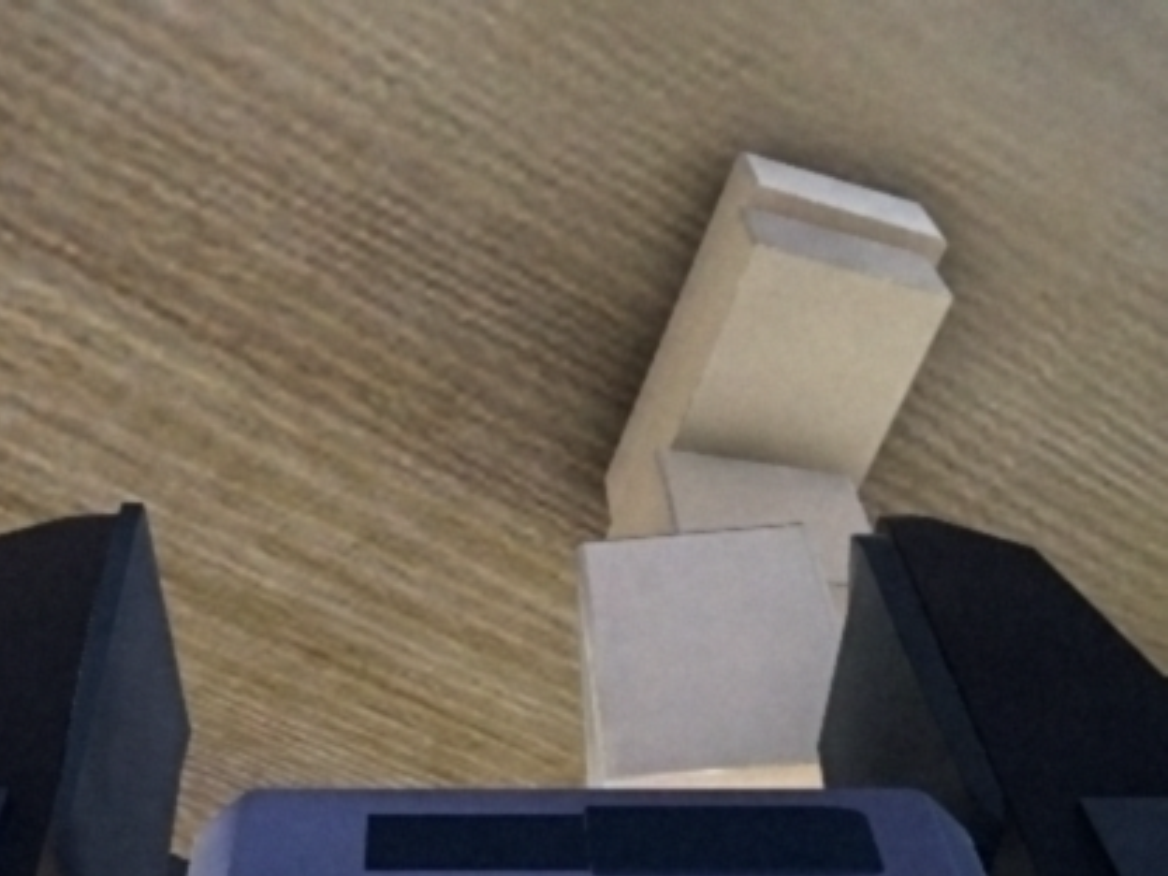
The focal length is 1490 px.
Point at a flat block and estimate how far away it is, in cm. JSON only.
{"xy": [804, 327], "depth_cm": 20.6}
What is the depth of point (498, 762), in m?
0.290
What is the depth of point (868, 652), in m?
0.112
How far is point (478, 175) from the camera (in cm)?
22.6
